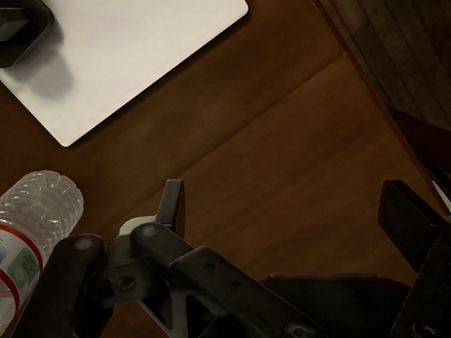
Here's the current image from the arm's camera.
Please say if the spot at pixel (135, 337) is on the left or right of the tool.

It's left for the spot at pixel (135, 337).

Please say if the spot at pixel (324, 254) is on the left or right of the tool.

It's right for the spot at pixel (324, 254).

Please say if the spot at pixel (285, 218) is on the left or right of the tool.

It's right for the spot at pixel (285, 218).

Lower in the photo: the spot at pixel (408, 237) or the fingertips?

The spot at pixel (408, 237) is lower in the photo.

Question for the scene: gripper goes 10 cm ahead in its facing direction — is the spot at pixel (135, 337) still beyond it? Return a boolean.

True

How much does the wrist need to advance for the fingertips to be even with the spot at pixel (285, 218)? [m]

The spot at pixel (285, 218) is 0.164 m ahead.

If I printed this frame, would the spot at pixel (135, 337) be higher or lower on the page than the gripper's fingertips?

The spot at pixel (135, 337) is lower in the frame.

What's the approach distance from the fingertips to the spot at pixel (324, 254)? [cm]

16.4 cm in the pointing direction.

